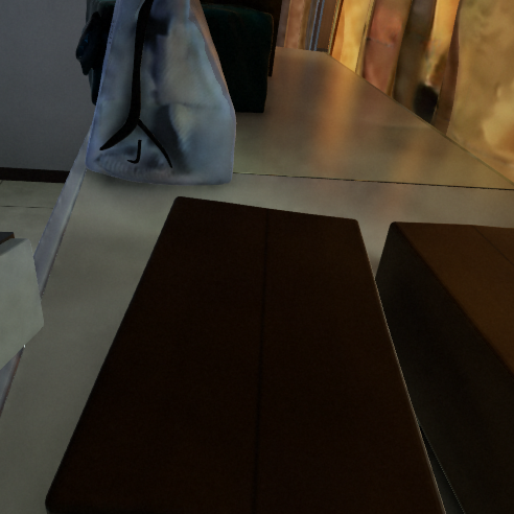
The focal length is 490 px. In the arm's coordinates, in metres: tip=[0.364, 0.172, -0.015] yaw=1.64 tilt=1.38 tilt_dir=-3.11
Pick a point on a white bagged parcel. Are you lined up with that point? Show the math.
White bagged parcel: at (148, 107)
Where the gripper would land if it went straight down: (253, 454)
Gap right in the picture ≈ -0.085 m
Gap up in the picture ≈ 0.252 m
Picture right, in the arm's axes = (cos(yaw), sin(yaw)) = (cos(1.64), sin(1.64)) = (-0.069, 0.998)
Picture up, in the arm's axes = (-sin(yaw), cos(yaw)) = (-0.998, -0.069)
Move = gap right * picture right + gap up * picture up = -0.085 * (-0.069, 0.998) + 0.252 * (-0.998, -0.069) = (-0.246, -0.102) m
New position = tip + move = (0.364, 0.172) + (-0.246, -0.102) = (0.118, 0.070) m
Length of the move = sqrt((-0.246)^2 + (-0.102)^2) = 0.266 m
Lined up (within 0.02 m)? 0.266 >= 0.02, so no
